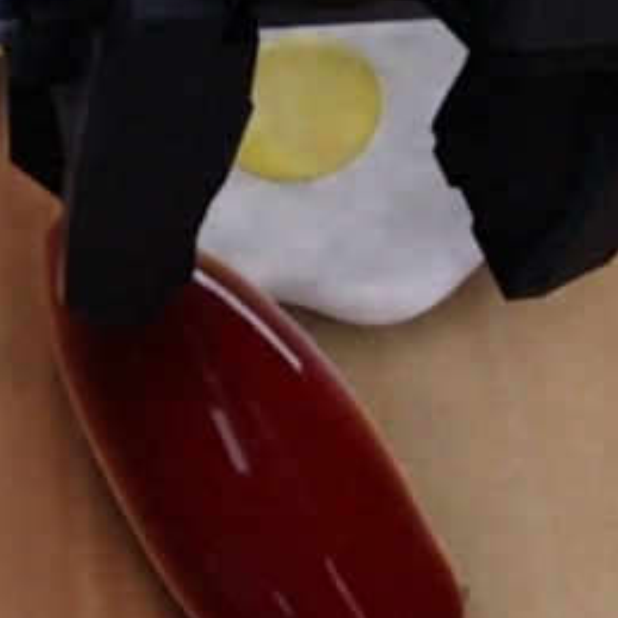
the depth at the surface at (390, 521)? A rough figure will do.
0.30m
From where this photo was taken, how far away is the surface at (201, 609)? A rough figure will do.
0.30m
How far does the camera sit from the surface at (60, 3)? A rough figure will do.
0.25m
